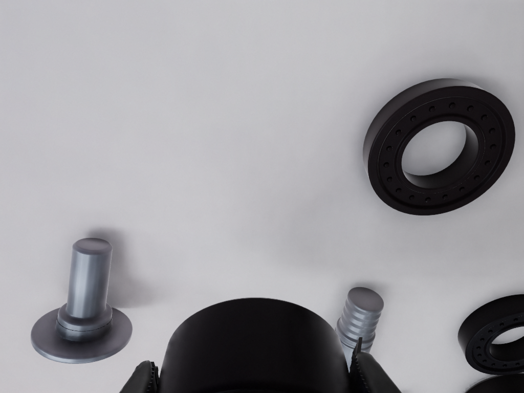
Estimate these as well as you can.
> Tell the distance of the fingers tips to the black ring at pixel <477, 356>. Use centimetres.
11.6
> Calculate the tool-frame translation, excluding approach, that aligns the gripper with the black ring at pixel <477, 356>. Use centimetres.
right 9.2, then down 5.5
